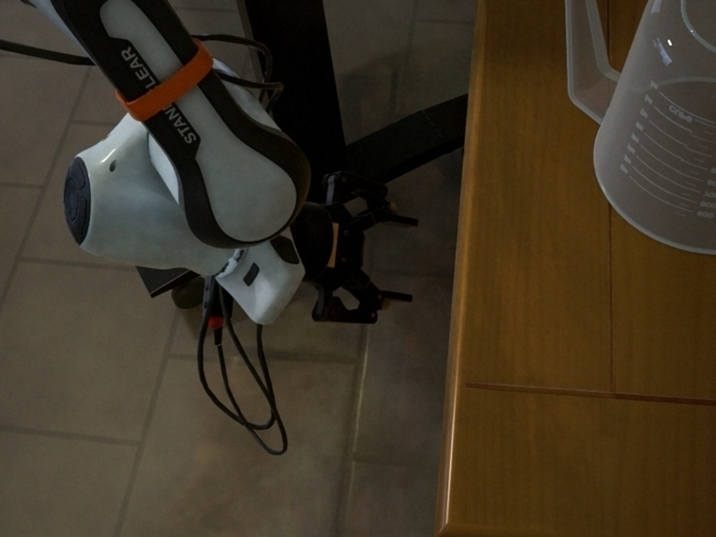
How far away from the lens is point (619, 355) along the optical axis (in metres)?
0.549

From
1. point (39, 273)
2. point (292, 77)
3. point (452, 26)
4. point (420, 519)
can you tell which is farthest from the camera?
point (452, 26)

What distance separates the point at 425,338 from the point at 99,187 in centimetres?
83.6

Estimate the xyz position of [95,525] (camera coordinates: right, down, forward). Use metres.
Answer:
(-0.366, 0.358, 1.433)

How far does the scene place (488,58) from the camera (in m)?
0.668

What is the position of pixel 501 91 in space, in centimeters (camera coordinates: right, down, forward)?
(9.1, -11.2, 65.2)

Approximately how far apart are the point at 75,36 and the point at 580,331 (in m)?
0.357

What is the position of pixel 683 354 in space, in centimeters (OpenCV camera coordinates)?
(17.3, 4.6, 54.6)

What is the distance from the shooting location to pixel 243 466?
1.462 m

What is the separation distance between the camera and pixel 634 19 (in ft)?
2.217

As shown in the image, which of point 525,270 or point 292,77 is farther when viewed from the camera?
point 292,77

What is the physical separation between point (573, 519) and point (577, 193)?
19.7 cm

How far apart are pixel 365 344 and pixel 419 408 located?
0.134 m

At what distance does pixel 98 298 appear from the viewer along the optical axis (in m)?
1.630

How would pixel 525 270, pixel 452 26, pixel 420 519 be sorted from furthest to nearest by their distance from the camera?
pixel 452 26
pixel 420 519
pixel 525 270

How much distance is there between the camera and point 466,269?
58.5cm

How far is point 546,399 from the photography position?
0.539 metres

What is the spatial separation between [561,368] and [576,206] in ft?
0.348

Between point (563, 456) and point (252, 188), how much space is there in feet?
1.002

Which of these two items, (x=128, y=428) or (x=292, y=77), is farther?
(x=128, y=428)

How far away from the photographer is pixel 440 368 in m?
1.517

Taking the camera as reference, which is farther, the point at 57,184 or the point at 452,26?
the point at 452,26

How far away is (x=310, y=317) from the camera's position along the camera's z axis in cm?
158.1
